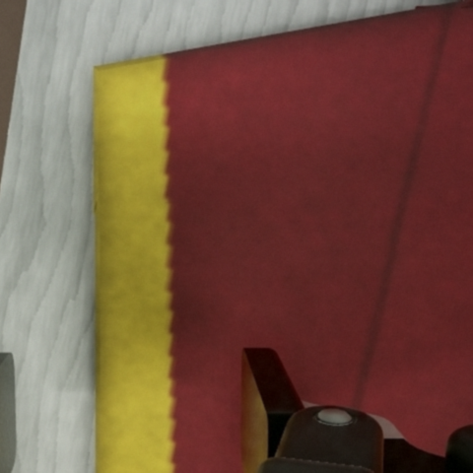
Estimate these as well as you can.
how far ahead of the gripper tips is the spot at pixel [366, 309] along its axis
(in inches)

0.5 in

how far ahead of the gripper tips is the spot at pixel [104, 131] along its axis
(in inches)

0.5 in

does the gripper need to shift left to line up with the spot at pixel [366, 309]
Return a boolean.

false

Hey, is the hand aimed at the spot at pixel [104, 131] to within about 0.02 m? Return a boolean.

false

